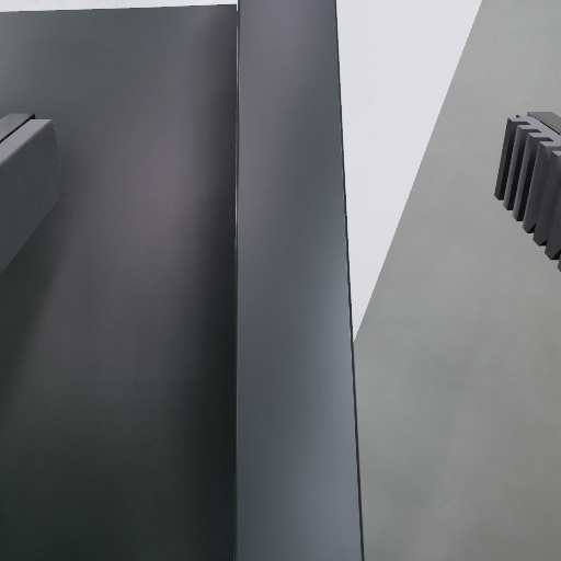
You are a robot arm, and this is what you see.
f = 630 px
Input: Gripper-to-pixel (106, 242) alignment offset, please. (in millimetres)
Output: 32 mm left / 20 mm down
Input: How far are the gripper fingertips from pixel (174, 221) in millimetres?
Output: Approx. 29 mm
Input: Give me the fingertip distance to pixel (83, 258). (in millimetres)
Output: Approx. 42 mm
Input: How far does the TCP still need to travel forward to reach the level of pixel (106, 242) in millimetres?
Output: Approx. 11 mm
